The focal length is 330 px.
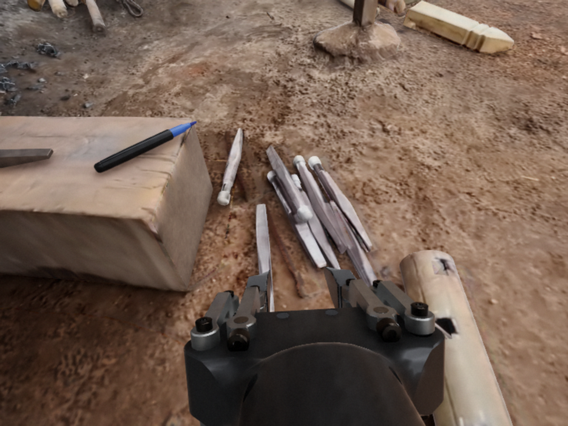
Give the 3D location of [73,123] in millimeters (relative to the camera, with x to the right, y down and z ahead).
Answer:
(-305, -129, 480)

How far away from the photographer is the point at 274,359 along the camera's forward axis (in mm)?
92

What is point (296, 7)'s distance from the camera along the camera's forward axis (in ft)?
3.55

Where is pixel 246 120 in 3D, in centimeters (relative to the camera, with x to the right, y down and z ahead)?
(-8.0, -20.0, 71.2)

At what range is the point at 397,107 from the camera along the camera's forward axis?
695mm

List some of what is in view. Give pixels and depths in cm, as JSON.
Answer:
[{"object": "grey metal blade", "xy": [272, 155], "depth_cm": 60.0}, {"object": "grey bar", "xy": [10, 158], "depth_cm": 40.1}, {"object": "black marker pen", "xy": [163, 135], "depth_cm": 41.8}, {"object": "pale wooden stake", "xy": [448, 26], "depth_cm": 90.3}]

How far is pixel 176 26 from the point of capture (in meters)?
1.02

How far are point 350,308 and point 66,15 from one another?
129.4 cm

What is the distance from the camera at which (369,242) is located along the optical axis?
46.2 centimetres

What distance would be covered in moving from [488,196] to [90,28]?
1.17 meters

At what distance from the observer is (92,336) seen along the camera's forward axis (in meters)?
0.41

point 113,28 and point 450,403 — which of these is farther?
point 113,28

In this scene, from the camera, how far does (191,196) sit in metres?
0.47

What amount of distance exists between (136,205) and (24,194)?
0.447 feet

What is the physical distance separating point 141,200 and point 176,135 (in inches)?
4.45

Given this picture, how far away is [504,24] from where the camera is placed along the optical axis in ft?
3.25

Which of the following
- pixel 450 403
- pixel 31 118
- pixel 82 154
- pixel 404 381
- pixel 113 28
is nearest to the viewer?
pixel 404 381

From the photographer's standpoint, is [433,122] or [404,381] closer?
[404,381]
